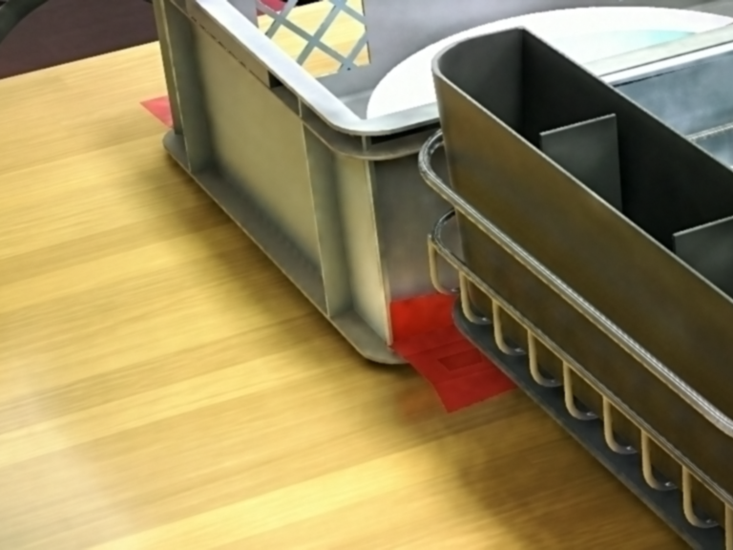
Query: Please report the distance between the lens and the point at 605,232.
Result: 1058 mm
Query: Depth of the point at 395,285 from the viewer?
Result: 1273 mm
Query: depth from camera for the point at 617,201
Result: 1142 mm
